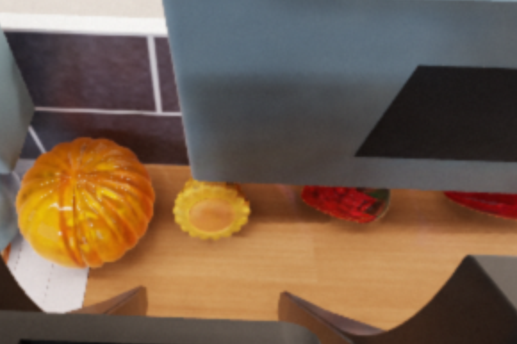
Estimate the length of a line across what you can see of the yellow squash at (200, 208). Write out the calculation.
True span ≈ 3.8 cm
Edges: (174, 205), (249, 215)
Span in the image = √((249 − 174)² + (215 − 205)²) = 76 px
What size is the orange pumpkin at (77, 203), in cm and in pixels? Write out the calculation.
True span ≈ 6.2 cm
Edges: (16, 203), (153, 203)
Span in the image = 153 − 16 = 137 px
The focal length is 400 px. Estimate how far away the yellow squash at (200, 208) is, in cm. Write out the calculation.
Depth = focal length × true span ÷ span in the image = 400 × 3.8 ÷ 76 = 20.0 cm
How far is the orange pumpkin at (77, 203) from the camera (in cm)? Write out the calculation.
Depth = focal length × true span ÷ span in the image = 400 × 6.2 ÷ 137 = 18.1 cm
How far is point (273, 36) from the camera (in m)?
0.096
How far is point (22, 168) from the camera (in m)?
0.234
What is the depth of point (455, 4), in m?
0.086
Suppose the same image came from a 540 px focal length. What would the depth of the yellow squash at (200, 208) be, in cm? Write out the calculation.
Depth = focal length × true span ÷ span in the image = 540 × 3.8 ÷ 76 = 27.0 cm
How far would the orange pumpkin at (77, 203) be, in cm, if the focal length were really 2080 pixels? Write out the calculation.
Depth = focal length × true span ÷ span in the image = 2080 × 6.2 ÷ 137 = 94.1 cm
